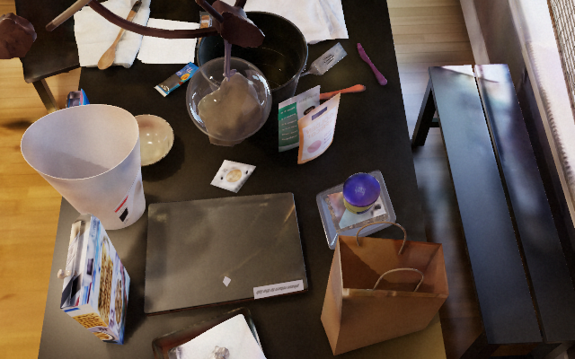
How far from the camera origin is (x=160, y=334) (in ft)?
4.99

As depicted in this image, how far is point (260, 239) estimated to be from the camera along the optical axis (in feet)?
5.31

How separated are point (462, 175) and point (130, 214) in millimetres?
1081

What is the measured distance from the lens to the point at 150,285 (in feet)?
5.11

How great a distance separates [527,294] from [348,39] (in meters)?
0.93

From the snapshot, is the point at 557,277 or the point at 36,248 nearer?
the point at 557,277

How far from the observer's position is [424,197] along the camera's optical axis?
2565 mm

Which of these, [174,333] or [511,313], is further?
[511,313]

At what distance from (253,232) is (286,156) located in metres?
0.26

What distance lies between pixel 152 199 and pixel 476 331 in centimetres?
128.3

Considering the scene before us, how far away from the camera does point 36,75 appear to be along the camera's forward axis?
2.31 metres

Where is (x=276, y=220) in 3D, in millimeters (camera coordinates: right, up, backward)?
(-29, -105, -1645)

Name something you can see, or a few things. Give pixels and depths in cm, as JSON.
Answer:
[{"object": "cereal box", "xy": [92, 307], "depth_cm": 128.0}, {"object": "tall white container", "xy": [92, 174], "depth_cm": 166.6}, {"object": "brown paper bag", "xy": [366, 280], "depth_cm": 147.5}, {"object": "small white packet", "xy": [229, 180], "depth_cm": 172.9}, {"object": "blue small packet", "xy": [170, 86], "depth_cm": 187.7}, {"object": "closed laptop", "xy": [244, 261], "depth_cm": 158.8}]

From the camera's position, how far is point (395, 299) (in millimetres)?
1324

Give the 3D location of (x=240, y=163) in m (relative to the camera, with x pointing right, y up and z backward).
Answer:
(-0.129, 0.043, -1.752)

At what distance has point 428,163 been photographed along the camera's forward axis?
8.679ft

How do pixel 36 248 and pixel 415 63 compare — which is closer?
pixel 36 248

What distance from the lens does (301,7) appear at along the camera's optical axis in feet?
6.69
